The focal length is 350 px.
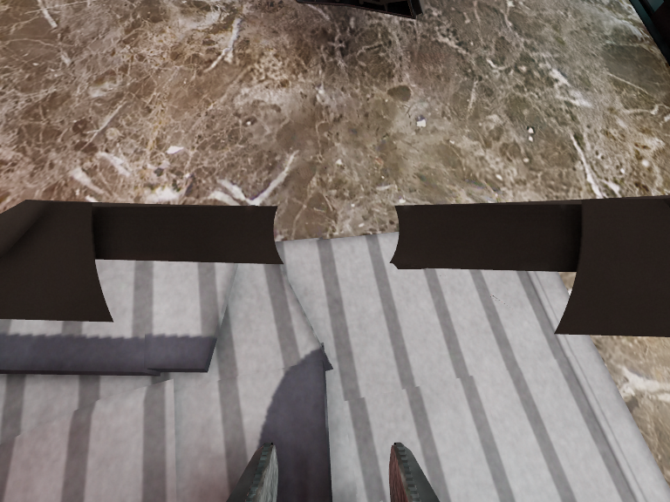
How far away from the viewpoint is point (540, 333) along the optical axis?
0.171 meters

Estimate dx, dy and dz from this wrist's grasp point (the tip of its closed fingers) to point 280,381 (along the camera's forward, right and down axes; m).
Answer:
(0.039, -0.022, -0.007)

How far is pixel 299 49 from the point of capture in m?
0.251

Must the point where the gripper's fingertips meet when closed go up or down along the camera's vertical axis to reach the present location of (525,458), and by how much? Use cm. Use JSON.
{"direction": "down", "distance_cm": 2.7}

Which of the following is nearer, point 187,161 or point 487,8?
point 187,161

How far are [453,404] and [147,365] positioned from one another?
0.128 m

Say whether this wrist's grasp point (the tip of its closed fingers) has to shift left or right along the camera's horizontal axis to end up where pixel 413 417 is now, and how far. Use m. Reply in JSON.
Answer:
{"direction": "right", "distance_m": 0.034}

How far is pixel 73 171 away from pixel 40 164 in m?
0.018

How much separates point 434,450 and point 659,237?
0.155 m

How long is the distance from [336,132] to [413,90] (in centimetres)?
7.3

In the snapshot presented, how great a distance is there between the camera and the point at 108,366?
5.29 inches

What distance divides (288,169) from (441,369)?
0.442ft

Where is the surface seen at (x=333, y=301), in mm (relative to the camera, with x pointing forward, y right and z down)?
(166, -1, 24)

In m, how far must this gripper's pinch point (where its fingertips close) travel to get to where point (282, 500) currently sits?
0.033

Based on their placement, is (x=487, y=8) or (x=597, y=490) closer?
(x=597, y=490)

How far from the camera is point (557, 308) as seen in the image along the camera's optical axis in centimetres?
17.8

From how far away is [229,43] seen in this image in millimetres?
245

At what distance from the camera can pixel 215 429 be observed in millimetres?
130

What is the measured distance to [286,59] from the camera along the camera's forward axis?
24.5cm

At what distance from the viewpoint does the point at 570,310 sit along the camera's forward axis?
15mm

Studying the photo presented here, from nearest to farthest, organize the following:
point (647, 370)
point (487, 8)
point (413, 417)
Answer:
1. point (413, 417)
2. point (647, 370)
3. point (487, 8)

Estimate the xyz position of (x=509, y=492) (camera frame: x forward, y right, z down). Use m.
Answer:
(0.140, 0.070, 0.097)

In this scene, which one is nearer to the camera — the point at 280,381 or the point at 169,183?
the point at 280,381

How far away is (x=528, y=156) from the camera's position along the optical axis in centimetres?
23.1

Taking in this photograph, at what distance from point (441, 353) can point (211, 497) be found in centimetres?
10.7

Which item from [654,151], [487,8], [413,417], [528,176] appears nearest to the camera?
[413,417]

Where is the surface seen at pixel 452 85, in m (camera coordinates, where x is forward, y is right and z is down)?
(0.253, 0.086, -0.121)
